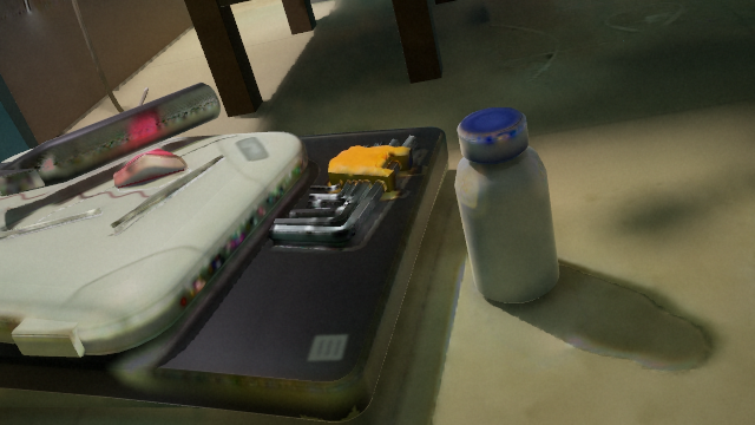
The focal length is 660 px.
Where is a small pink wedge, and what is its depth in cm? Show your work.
Position in the image: (132, 175)
Edge pixels: (113, 175), (180, 157)
Size in the image = √((180 − 113)² + (175 − 157)²) = 69 px
True size ≈ 4.1 cm
Distance from the camera = focal length × true size / size in the image = 660 × 4.1 / 69 = 39.2 cm
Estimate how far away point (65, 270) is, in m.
0.327
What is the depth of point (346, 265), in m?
0.330
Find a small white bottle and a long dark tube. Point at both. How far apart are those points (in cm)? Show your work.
Small white bottle: pixel (490, 226), depth ≈ 30.9 cm
Long dark tube: pixel (186, 103), depth ≈ 44.2 cm
Gap across the image ≈ 19.7 cm
Depth gap = 44.2 − 30.9 = 13.3 cm
Distance = √(gap across the image² + depth gap²) = √(19.7² + 13.3²) = 23.8 cm
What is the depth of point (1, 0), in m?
0.719
